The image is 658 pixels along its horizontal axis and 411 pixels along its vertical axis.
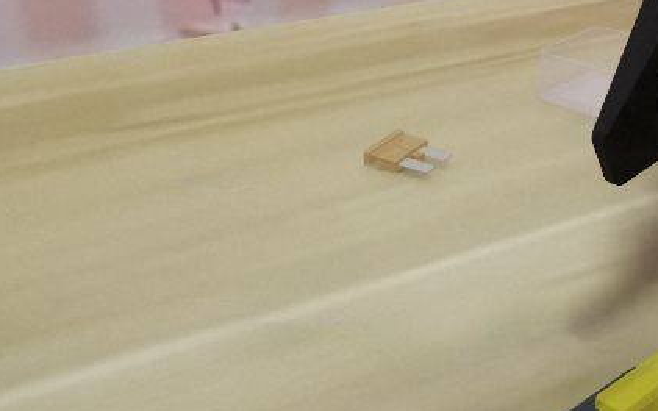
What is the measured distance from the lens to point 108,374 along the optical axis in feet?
0.540

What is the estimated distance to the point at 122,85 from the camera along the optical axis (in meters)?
0.294

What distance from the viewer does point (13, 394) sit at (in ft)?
0.527

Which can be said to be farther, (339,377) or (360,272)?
(360,272)

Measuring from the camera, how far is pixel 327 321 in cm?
17.6

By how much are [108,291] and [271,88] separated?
0.119 metres

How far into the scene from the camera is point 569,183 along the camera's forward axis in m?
0.224

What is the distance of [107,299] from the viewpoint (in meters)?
0.186

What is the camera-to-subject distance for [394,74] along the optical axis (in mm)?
297

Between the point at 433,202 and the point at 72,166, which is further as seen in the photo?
the point at 72,166

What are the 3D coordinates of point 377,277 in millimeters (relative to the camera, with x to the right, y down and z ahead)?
(11, 16, 189)

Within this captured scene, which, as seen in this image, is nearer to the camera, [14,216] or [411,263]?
[411,263]

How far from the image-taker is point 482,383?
15.8 cm

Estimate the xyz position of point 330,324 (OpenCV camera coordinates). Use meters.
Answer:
(0.000, 0.024, 0.175)

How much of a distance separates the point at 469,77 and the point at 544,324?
13.9 centimetres

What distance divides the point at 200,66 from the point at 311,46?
44 millimetres

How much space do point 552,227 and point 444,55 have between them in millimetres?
124

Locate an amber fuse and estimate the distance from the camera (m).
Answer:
[389,155], 0.233 m
